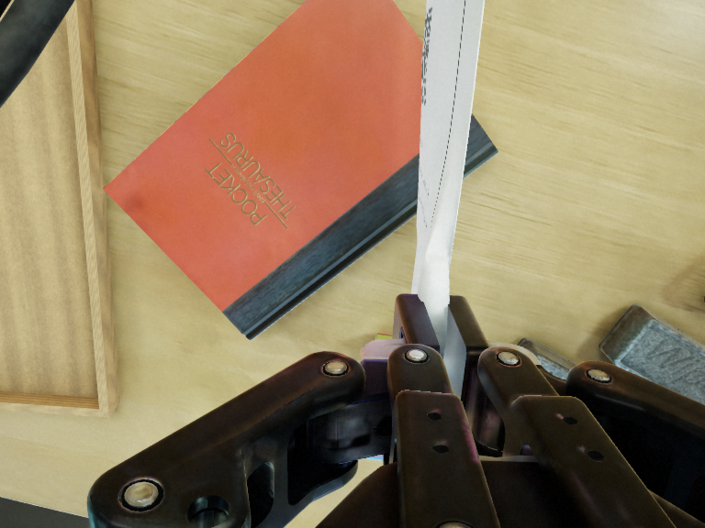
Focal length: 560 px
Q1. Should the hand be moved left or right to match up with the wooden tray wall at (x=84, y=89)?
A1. left

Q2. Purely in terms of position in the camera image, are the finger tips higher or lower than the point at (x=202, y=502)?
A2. higher

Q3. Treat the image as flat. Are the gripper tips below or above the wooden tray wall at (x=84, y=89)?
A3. below

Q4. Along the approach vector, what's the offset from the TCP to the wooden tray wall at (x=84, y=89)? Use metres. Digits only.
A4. 0.274

